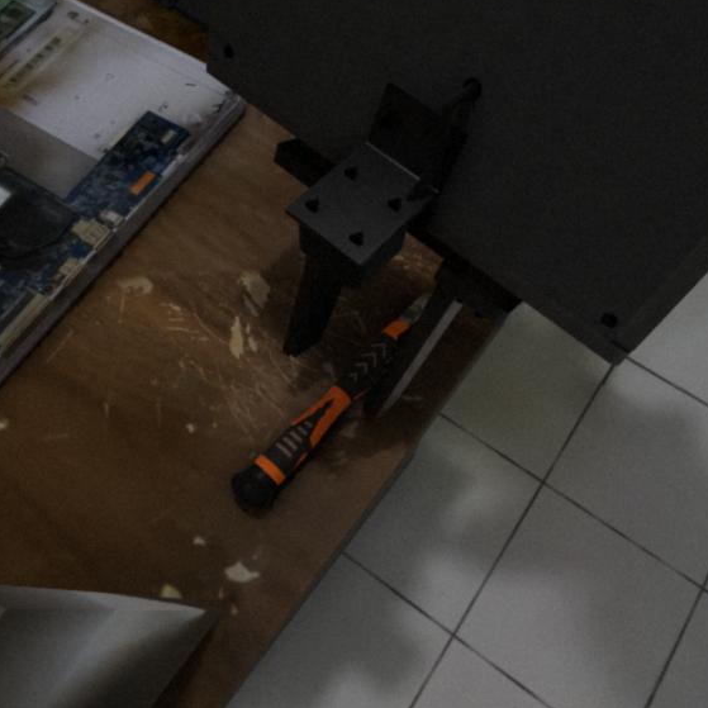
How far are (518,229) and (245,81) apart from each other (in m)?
0.10

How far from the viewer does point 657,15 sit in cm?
12.7

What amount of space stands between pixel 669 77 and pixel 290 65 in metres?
0.11

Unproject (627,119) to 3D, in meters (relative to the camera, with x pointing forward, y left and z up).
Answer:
(0.138, -0.062, 0.053)

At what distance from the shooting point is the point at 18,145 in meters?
0.34

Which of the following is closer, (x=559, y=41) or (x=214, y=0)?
(x=559, y=41)

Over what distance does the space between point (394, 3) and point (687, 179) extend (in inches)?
3.36

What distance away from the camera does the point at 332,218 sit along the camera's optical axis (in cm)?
16.5

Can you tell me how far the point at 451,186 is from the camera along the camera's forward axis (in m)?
0.17

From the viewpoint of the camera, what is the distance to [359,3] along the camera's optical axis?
165 millimetres

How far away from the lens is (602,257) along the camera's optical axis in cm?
15.4

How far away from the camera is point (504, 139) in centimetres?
15.6

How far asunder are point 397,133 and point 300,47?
40 millimetres

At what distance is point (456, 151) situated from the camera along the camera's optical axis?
0.16 metres

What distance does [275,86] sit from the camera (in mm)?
192

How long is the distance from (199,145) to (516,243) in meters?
0.23

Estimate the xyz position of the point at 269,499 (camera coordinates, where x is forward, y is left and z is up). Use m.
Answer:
(0.259, 0.037, -0.064)

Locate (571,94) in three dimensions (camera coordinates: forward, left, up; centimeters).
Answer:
(14.3, -5.1, 6.1)

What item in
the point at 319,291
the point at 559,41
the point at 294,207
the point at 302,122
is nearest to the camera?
the point at 559,41

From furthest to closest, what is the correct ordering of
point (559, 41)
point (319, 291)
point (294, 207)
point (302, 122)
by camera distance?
point (319, 291) > point (302, 122) > point (294, 207) > point (559, 41)

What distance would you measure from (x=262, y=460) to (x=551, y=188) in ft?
0.54

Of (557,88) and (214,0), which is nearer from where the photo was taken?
(557,88)

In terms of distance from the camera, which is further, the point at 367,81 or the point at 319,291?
the point at 319,291
